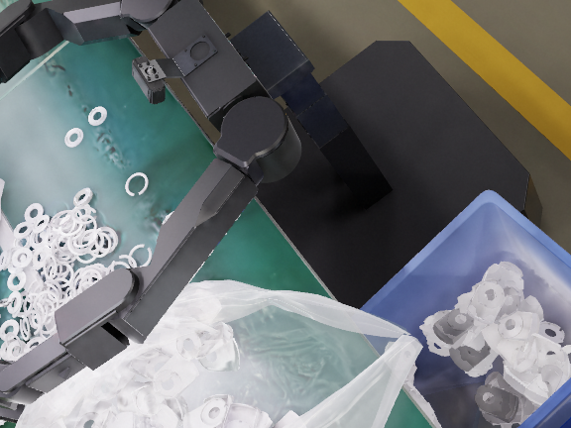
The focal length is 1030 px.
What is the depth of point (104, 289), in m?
1.734
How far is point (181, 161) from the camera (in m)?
2.100
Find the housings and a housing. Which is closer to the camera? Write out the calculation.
Housings: at (471, 343), depth ≈ 212.3 cm
Housing: at (193, 426), depth ≈ 180.6 cm
Compare the depths: 180.6 < 212.3
Closer: housing
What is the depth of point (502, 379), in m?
2.025
